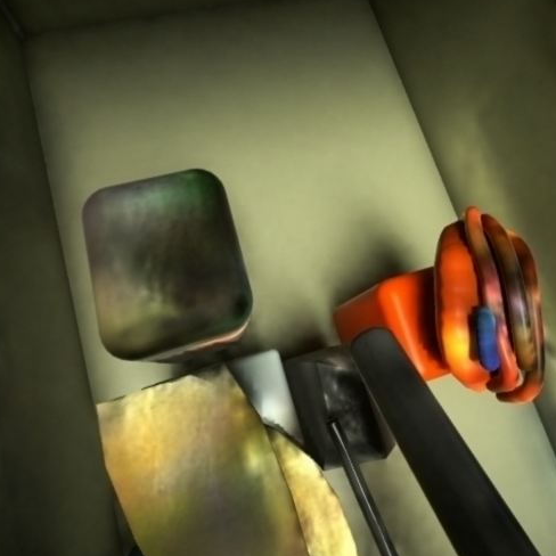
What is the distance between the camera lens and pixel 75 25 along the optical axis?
12.80 inches

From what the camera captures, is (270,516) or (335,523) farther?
(335,523)

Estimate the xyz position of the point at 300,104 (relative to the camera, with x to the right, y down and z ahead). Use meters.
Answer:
(0.020, -0.154, 0.335)

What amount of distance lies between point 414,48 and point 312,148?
0.12m

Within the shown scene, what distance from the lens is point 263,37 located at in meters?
0.35

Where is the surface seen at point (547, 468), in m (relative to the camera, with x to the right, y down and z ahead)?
(0.205, 0.145, 0.288)

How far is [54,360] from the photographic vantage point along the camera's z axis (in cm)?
22.3

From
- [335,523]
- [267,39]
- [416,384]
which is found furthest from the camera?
[267,39]

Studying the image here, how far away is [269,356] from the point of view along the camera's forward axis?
18.9 cm

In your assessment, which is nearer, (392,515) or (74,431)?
(74,431)

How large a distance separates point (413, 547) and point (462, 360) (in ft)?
0.63

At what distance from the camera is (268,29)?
0.35 m

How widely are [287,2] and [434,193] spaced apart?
0.745ft

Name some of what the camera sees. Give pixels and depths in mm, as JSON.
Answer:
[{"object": "dark case", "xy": [140, 245], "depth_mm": 155}]

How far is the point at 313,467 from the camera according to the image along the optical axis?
0.17 metres

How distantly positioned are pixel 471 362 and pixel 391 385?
6.2cm

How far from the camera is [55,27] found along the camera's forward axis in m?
0.32

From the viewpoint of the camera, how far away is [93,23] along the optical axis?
32.8 centimetres
